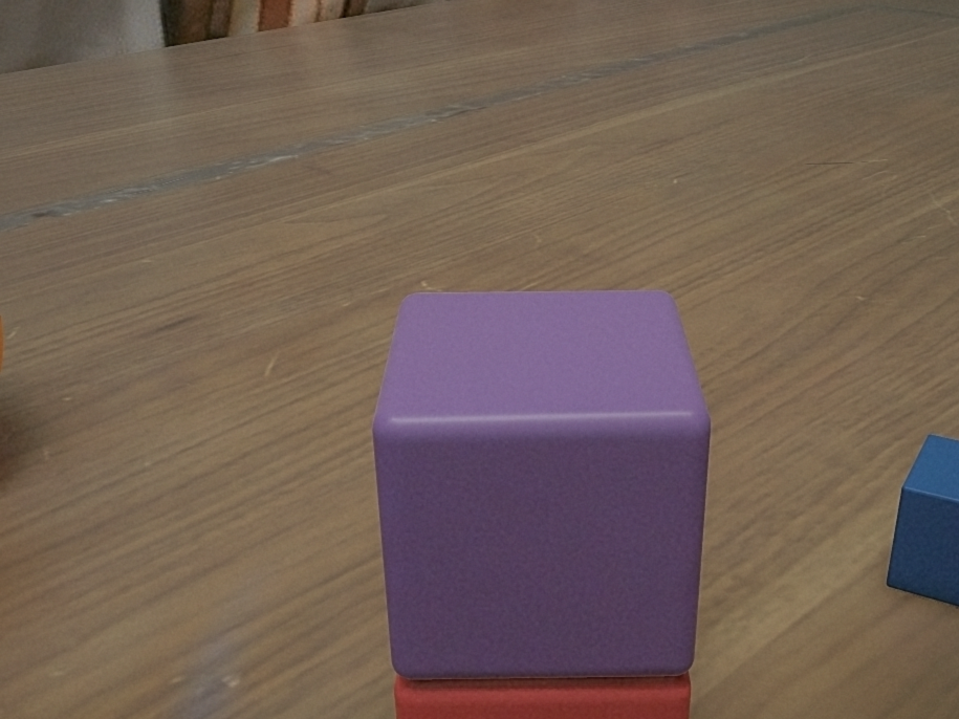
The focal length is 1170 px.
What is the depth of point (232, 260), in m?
0.419
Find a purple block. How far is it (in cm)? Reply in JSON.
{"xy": [572, 522], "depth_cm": 14.6}
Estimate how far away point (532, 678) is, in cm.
16.1
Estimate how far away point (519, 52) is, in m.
0.739
